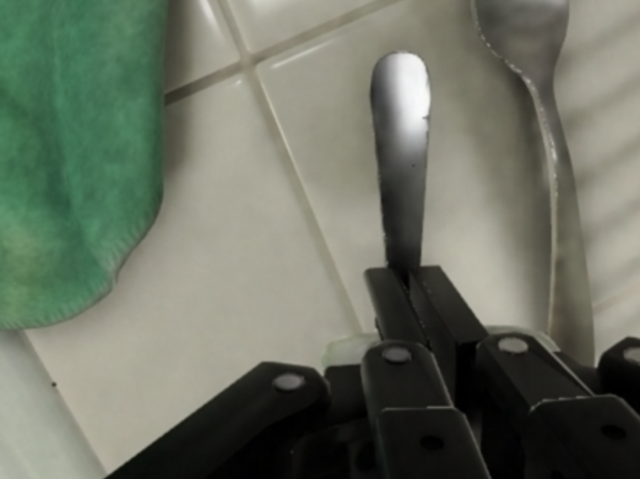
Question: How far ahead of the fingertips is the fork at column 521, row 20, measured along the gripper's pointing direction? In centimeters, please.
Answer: 4.8

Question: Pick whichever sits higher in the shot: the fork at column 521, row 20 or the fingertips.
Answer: the fork at column 521, row 20

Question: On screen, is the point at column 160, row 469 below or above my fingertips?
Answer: below

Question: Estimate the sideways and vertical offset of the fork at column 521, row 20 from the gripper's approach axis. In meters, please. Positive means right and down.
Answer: (0.039, -0.059)

